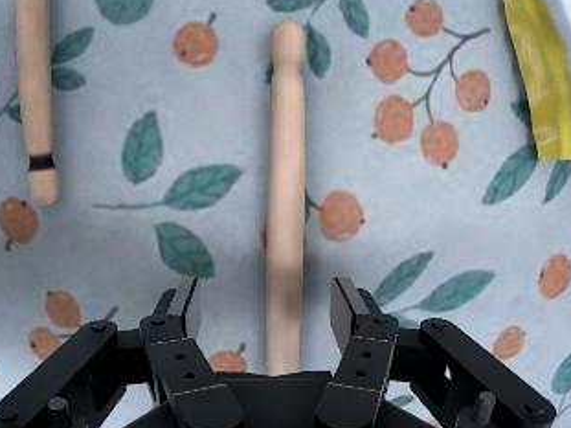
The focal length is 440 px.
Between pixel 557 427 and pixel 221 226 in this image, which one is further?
pixel 557 427

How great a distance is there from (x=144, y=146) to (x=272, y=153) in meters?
0.06

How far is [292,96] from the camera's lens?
17.7cm

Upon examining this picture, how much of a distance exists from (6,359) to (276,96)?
0.22 m

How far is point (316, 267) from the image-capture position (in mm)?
212

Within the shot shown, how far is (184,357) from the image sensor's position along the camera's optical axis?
0.346 ft

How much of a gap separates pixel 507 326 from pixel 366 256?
4.12 inches

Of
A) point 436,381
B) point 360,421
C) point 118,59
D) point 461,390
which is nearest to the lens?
point 360,421

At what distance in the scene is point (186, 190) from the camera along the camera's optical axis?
7.82 inches

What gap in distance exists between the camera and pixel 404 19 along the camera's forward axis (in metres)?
0.19

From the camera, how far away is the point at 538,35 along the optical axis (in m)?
0.18

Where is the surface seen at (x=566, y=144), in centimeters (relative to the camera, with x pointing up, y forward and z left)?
(3.4, 19.0, -14.4)

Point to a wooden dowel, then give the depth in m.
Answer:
[287, 274], 0.194 m

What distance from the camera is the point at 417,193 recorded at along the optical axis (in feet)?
0.68

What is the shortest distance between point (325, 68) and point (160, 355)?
14.2 centimetres

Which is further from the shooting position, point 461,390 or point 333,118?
point 333,118

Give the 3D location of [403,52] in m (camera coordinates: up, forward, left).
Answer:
(0.075, 0.190, -0.056)

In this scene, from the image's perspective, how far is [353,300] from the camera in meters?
0.15
